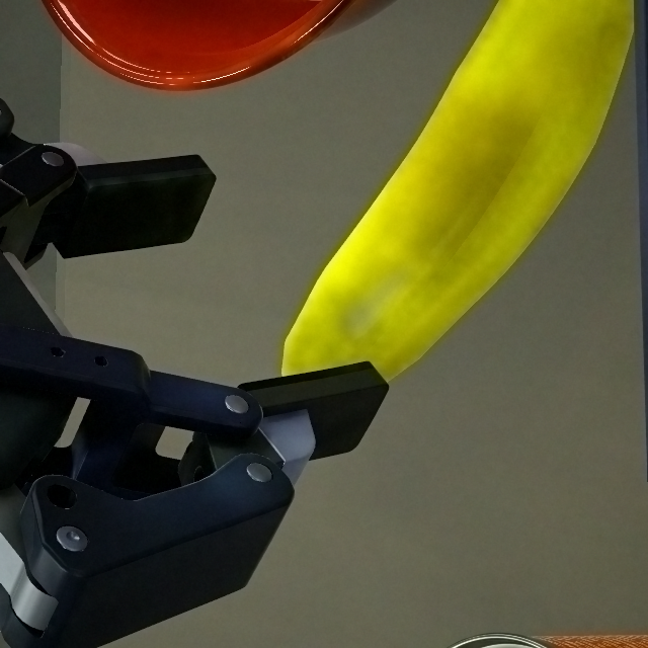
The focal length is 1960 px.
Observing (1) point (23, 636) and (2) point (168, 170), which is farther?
(2) point (168, 170)

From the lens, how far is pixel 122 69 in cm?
50.1

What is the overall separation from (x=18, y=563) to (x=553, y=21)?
6.98 inches

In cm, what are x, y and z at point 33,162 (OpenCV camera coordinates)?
(-6.4, -3.5, 42.9)

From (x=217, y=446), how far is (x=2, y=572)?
0.06 m

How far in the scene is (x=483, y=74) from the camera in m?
0.45

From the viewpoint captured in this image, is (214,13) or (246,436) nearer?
(246,436)

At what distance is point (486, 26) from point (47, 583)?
0.18m

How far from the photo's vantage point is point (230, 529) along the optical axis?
0.37 m

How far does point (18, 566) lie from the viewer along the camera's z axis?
1.158ft

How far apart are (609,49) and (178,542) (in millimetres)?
163

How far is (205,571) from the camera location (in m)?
0.37

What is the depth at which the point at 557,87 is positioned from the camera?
0.44 meters

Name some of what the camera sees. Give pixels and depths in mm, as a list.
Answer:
- banana [542, 125]: 443 mm

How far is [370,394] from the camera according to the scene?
42.1cm

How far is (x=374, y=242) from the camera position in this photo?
1.522 ft

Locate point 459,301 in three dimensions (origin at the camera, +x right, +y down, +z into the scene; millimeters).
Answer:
(32, -5, 468)

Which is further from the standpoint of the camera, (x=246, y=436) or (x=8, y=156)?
(x=8, y=156)
